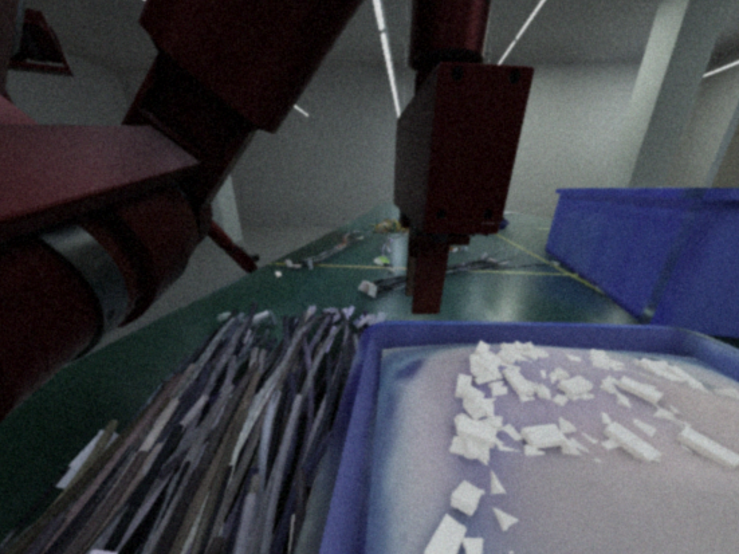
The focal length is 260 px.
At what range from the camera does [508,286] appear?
0.464m

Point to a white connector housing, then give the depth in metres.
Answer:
(474,431), 0.135 metres

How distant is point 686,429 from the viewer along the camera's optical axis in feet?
0.423

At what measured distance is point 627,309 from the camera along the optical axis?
13.86 inches

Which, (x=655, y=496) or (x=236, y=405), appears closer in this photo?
(x=655, y=496)

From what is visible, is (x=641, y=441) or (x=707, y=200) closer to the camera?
(x=641, y=441)

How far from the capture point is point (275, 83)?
0.432 feet

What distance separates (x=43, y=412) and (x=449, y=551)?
1.040 feet

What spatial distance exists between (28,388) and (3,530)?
153 millimetres

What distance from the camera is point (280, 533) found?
116 millimetres

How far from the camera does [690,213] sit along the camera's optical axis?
0.902 ft

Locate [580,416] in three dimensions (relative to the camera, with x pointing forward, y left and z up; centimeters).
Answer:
(14.6, -13.0, -8.7)

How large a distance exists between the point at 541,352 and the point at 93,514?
28.7cm

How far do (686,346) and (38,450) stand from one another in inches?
21.77

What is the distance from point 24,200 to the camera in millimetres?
69

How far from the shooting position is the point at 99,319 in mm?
97

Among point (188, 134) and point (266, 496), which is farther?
point (188, 134)

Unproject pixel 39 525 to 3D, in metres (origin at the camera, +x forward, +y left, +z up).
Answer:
(0.116, 0.144, -0.110)
